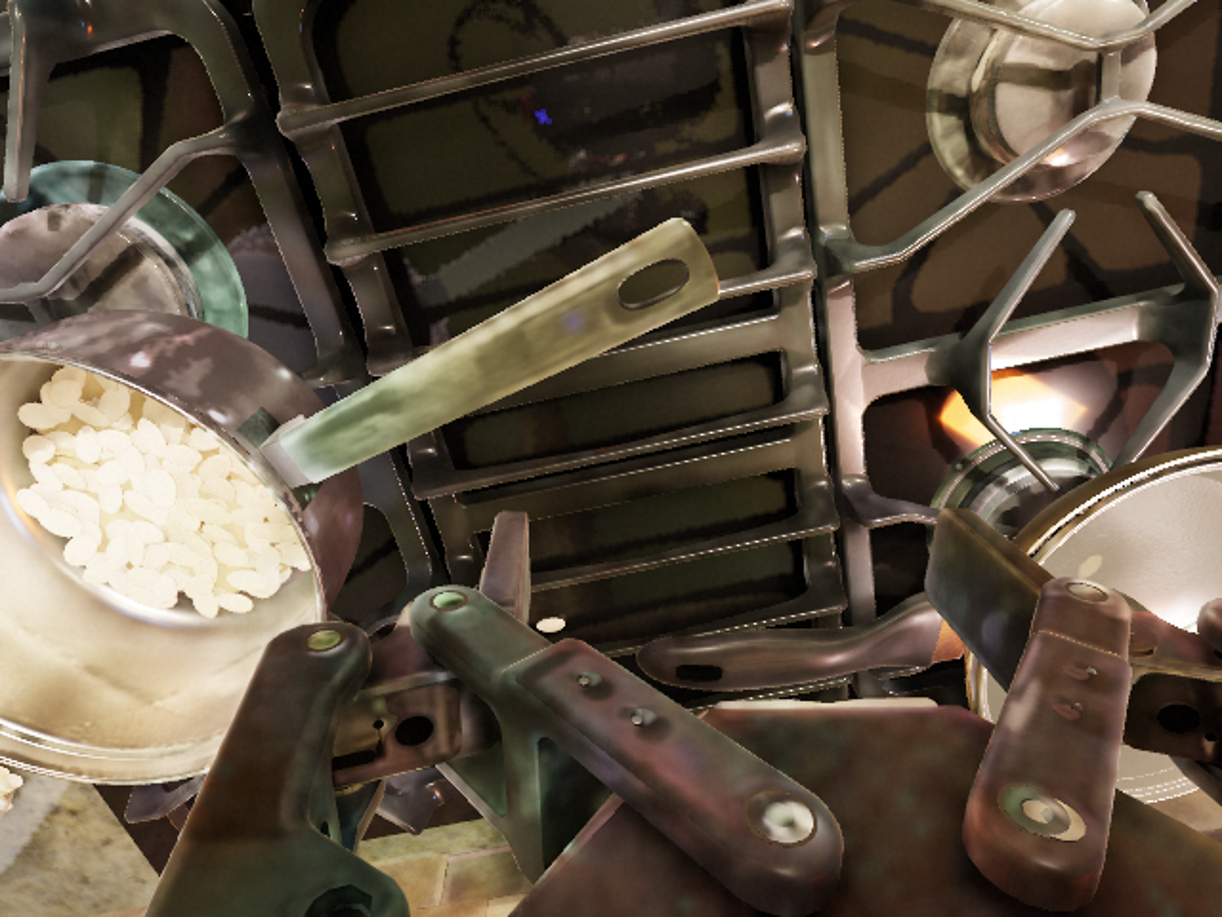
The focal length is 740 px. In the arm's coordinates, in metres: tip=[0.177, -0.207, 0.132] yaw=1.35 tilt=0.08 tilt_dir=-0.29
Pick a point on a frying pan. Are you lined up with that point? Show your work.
Frying pan: at (694, 661)
Where the gripper would land: (645, 301)
Gap right in the image ≈ 0.018 m
Gap up in the image ≈ -0.130 m
Image right, in the arm's axes = (cos(yaw), sin(yaw)) = (cos(1.35), sin(1.35)) = (0.219, 0.976)
Image up, in the arm's axes = (-sin(yaw), cos(yaw)) = (-0.976, 0.219)
Move = gap right × image right + gap up × image up = 0.018 × (0.219, 0.976) + (-0.130) × (-0.976, 0.219) = (0.131, -0.011) m
Goal = tip + move = (0.177, -0.207) + (0.131, -0.011) = (0.308, -0.218) m
Length of the move = √(0.131² + (-0.011)²) = 0.131 m
Lined up (within 0.02 m)? 0.131 ≥ 0.02, so no
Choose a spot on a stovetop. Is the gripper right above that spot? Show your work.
Stovetop: at (245, 121)
Where the gripper would land: (645, 301)
Gap right in the image ≈ -0.166 m
Gap up in the image ≈ 0.079 m
Image right, in the arm's axes = (cos(yaw), sin(yaw)) = (cos(1.35), sin(1.35)) = (0.219, 0.976)
Image up, in the arm's axes = (-sin(yaw), cos(yaw)) = (-0.976, 0.219)
Move = gap right × image right + gap up × image up = -0.166 × (0.219, 0.976) + 0.079 × (-0.976, 0.219) = (-0.113, -0.145) m
Goal = tip + move = (0.177, -0.207) + (-0.113, -0.145) = (0.064, -0.352) m
Length of the move = √((-0.113)² + (-0.145)²) = 0.184 m
Lined up (within 0.02 m)? 0.184 ≥ 0.02, so no
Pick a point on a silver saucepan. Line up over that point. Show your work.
Silver saucepan: at (184, 686)
Where the gripper would land: (645, 301)
Gap right in the image ≈ -0.211 m
Gap up in the image ≈ -0.154 m
Image right, in the arm's axes = (cos(yaw), sin(yaw)) = (cos(1.35), sin(1.35)) = (0.219, 0.976)
Image up, in the arm's axes = (-sin(yaw), cos(yaw)) = (-0.976, 0.219)
Move = gap right × image right + gap up × image up = -0.211 × (0.219, 0.976) + (-0.154) × (-0.976, 0.219) = (0.104, -0.240) m
Goal = tip + move = (0.177, -0.207) + (0.104, -0.240) = (0.281, -0.447) m
Length of the move = √(0.104² + (-0.240)²) = 0.262 m
Lined up already (within 0.02 m)? 0.262 ≥ 0.02, so no
